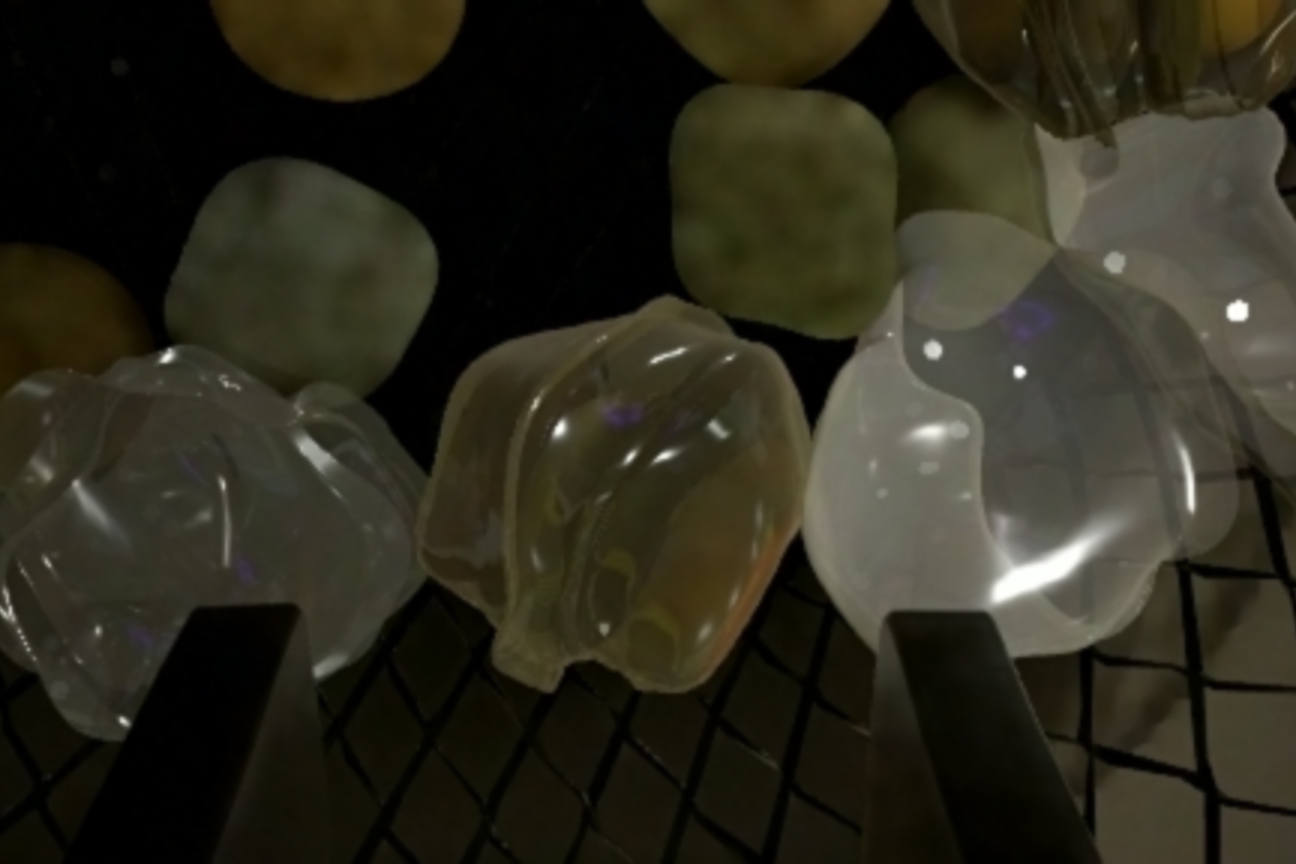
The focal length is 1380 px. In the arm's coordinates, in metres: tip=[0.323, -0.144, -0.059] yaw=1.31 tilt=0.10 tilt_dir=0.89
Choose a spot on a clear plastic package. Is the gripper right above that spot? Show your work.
Clear plastic package: pixel (634, 538)
Spot straight below the gripper: (564, 522)
Error right in the picture ≈ 0.005 m
Error up in the picture ≈ -0.001 m
Picture right, in the arm's axes = (cos(yaw), sin(yaw)) = (cos(1.31), sin(1.31)) = (0.258, 0.966)
Picture up, in the arm's axes = (-sin(yaw), cos(yaw)) = (-0.966, 0.258)
Move = error right * picture right + error up * picture up = 0.005 * (0.258, 0.966) + (-0.001) * (-0.966, 0.258) = (0.002, 0.005) m
Target = tip + move = (0.323, -0.144) + (0.002, 0.005) = (0.325, -0.139) m
Distance to move = sqrt(0.002^2 + 0.005^2) = 0.005 m
Lined up (within 0.02 m)? 0.005 < 0.02, so yes
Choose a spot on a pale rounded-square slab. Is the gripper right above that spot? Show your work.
Pale rounded-square slab: pixel (265, 292)
Spot straight below the gripper: (564, 522)
Error right in the picture ≈ -0.027 m
Error up in the picture ≈ 0.013 m
Picture right, in the arm's axes = (cos(yaw), sin(yaw)) = (cos(1.31), sin(1.31)) = (0.258, 0.966)
Picture up, in the arm's axes = (-sin(yaw), cos(yaw)) = (-0.966, 0.258)
Move = error right * picture right + error up * picture up = -0.027 * (0.258, 0.966) + 0.013 * (-0.966, 0.258) = (-0.020, -0.023) m
Target = tip + move = (0.323, -0.144) + (-0.020, -0.023) = (0.303, -0.167) m
Distance to move = sqrt((-0.020)^2 + (-0.023)^2) = 0.030 m
Lined up (within 0.02 m)? 0.030 >= 0.02, so no
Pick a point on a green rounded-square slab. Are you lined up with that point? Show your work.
Green rounded-square slab: pixel (751, 154)
Spot straight below the gripper: (564, 522)
Error right in the picture ≈ 0.020 m
Error up in the picture ≈ 0.026 m
Picture right, in the arm's axes = (cos(yaw), sin(yaw)) = (cos(1.31), sin(1.31)) = (0.258, 0.966)
Picture up, in the arm's axes = (-sin(yaw), cos(yaw)) = (-0.966, 0.258)
Move = error right * picture right + error up * picture up = 0.020 * (0.258, 0.966) + 0.026 * (-0.966, 0.258) = (-0.020, 0.026) m
Target = tip + move = (0.323, -0.144) + (-0.020, 0.026) = (0.303, -0.118) m
Distance to move = sqrt((-0.020)^2 + 0.026^2) = 0.033 m
Lined up (within 0.02 m)? 0.033 >= 0.02, so no
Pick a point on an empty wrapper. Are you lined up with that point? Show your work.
Empty wrapper: pixel (1018, 397)
Spot straight below the gripper: (564, 522)
Error right in the picture ≈ 0.041 m
Error up in the picture ≈ 0.008 m
Picture right, in the arm's axes = (cos(yaw), sin(yaw)) = (cos(1.31), sin(1.31)) = (0.258, 0.966)
Picture up, in the arm's axes = (-sin(yaw), cos(yaw)) = (-0.966, 0.258)
Move = error right * picture right + error up * picture up = 0.041 * (0.258, 0.966) + 0.008 * (-0.966, 0.258) = (0.003, 0.042) m
Target = tip + move = (0.323, -0.144) + (0.003, 0.042) = (0.326, -0.102) m
Distance to move = sqrt(0.003^2 + 0.042^2) = 0.042 m
Lined up (within 0.02 m)? 0.042 >= 0.02, so no
